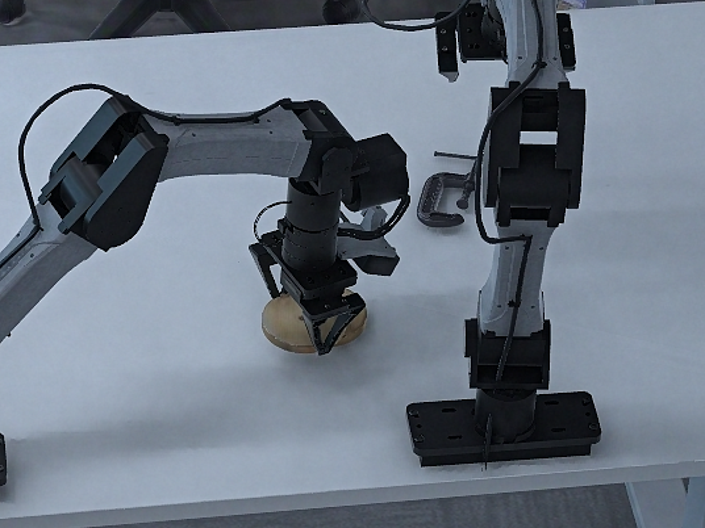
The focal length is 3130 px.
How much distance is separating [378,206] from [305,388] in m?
0.210

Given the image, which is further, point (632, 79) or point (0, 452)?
point (632, 79)

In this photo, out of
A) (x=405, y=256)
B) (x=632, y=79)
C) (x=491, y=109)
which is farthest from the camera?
(x=632, y=79)

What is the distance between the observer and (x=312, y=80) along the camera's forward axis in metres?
3.744

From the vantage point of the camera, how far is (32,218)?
310.7 cm

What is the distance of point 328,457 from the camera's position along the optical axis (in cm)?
327.7

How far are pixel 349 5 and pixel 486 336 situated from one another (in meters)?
1.848

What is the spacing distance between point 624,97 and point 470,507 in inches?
28.87

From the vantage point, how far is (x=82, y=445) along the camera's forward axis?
10.750 feet

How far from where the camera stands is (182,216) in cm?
355.3

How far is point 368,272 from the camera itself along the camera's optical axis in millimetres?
3334

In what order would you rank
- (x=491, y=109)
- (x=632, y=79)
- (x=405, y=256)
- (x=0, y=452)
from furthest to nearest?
1. (x=632, y=79)
2. (x=405, y=256)
3. (x=0, y=452)
4. (x=491, y=109)

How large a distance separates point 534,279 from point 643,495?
1156 mm

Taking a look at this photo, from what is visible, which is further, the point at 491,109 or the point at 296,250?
the point at 296,250

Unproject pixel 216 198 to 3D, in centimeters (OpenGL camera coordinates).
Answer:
(-15.6, 7.4, -357.7)

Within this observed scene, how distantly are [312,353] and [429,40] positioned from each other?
575 millimetres

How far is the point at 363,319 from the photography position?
11.220 feet

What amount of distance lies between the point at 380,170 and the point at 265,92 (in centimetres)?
49.3

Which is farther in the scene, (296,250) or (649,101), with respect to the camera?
(649,101)

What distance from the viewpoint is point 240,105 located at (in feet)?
12.150

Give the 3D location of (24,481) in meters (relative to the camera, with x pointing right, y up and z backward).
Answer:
(-0.340, -0.225, -3.235)

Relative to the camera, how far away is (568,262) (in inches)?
138.56

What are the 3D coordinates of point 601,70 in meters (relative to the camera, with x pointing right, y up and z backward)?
(0.301, 0.234, -3.779)
